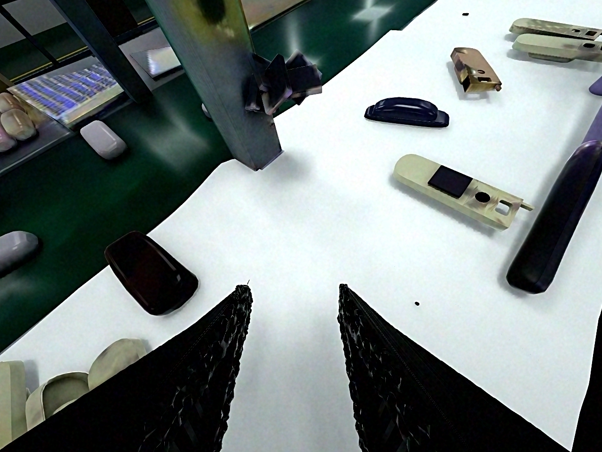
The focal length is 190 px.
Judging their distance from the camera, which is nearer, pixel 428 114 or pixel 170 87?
pixel 428 114

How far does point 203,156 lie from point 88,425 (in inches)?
10.98

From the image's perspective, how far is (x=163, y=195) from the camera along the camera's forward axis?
0.763ft

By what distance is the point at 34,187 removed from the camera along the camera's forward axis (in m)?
0.270

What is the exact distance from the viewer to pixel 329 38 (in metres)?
0.384

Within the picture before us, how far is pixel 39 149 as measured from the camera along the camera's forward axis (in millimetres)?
313

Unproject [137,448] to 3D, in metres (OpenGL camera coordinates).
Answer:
(-0.027, -0.036, -0.031)

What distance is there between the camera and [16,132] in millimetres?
315

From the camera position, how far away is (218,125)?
19.8 cm

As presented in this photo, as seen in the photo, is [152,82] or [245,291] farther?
[152,82]

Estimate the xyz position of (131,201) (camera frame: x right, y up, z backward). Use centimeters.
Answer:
(-20.9, 2.9, -23.4)

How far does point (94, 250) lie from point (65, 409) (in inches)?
9.93

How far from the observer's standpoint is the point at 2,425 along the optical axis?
12.3cm

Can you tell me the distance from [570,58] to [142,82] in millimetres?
640

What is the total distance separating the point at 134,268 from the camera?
15.8cm

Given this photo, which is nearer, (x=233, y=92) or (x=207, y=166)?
(x=233, y=92)

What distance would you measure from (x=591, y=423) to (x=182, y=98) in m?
1.361
